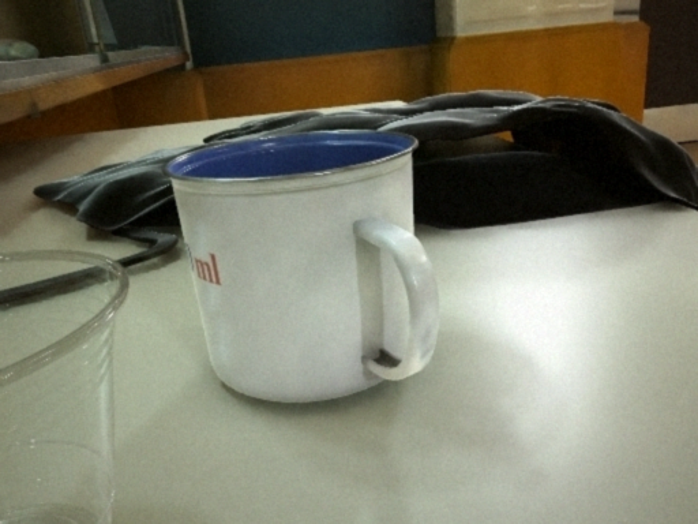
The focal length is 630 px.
Query: Which is closer: the spot at pixel (6, 158), the spot at pixel (180, 500)? Answer in a sentence.
Result: I'd say the spot at pixel (180, 500).
Query: Which is closer: the spot at pixel (559, 158), the spot at pixel (51, 178)? Answer in a sentence.
Result: I'd say the spot at pixel (559, 158).
Query: Which is closer: the spot at pixel (457, 416), the spot at pixel (415, 153)? Answer in a sentence.
Result: I'd say the spot at pixel (457, 416).
Query: What depth does the camera see the spot at pixel (210, 216) at? Tell me briefly.
Result: Estimated at 0.214 meters.
Query: If you stretched a string from the spot at pixel (457, 416) straight to the spot at pixel (6, 158), how long would it be? Tell me briefly.
Result: Straight line: 0.941 meters.
Query: Could you tell me how far apart the spot at pixel (210, 216) and the spot at pixel (51, 178) really are? Tell me briefly.
Result: 0.631 meters
Query: From the spot at pixel (559, 158), how far is the spot at pixel (415, 153)? Tell me briefly.
Result: roughly 0.251 meters
